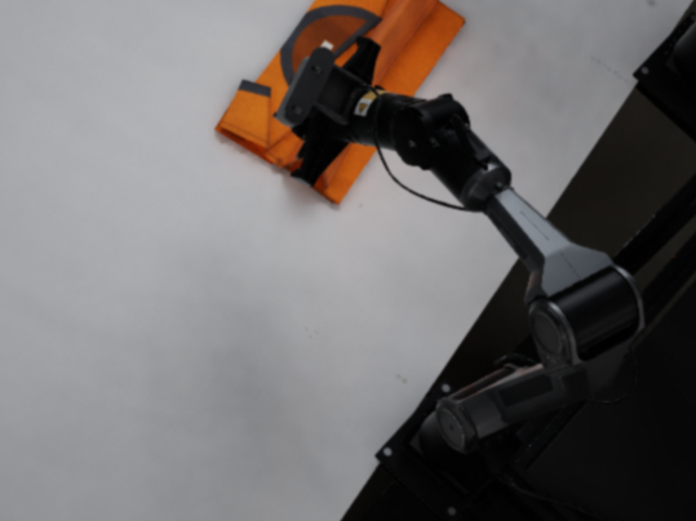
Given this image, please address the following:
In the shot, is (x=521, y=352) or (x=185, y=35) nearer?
(x=185, y=35)

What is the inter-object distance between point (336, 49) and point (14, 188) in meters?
0.42

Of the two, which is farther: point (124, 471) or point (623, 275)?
point (124, 471)

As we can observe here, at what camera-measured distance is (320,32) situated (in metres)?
3.00

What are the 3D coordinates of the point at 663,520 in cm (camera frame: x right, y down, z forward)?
(35.2, 29.1, 291.4)

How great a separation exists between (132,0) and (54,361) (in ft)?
1.48

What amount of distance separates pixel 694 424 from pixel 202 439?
57.9 centimetres

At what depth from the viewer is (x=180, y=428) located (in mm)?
2785

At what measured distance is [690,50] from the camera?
3.04 metres

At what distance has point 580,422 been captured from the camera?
2931 mm

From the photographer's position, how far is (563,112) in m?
3.06

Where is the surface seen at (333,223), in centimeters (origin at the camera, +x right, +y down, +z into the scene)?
(-1.6, -4.1, 292.5)

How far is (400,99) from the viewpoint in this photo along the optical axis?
258.8cm

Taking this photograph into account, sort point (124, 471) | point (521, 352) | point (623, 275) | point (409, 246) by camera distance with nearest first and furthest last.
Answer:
point (623, 275) < point (124, 471) < point (409, 246) < point (521, 352)

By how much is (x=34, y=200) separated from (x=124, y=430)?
27.6 centimetres

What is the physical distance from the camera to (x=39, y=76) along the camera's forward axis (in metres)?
2.89

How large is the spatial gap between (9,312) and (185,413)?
0.22 metres

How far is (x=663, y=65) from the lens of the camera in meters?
3.07

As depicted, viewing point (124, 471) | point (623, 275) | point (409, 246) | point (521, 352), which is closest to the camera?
point (623, 275)

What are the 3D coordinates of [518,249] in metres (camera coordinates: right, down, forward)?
(0.162, -0.010, 2.475)

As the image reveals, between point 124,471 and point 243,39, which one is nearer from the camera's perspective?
point 124,471

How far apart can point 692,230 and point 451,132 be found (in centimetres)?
145.7

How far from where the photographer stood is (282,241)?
9.513 feet
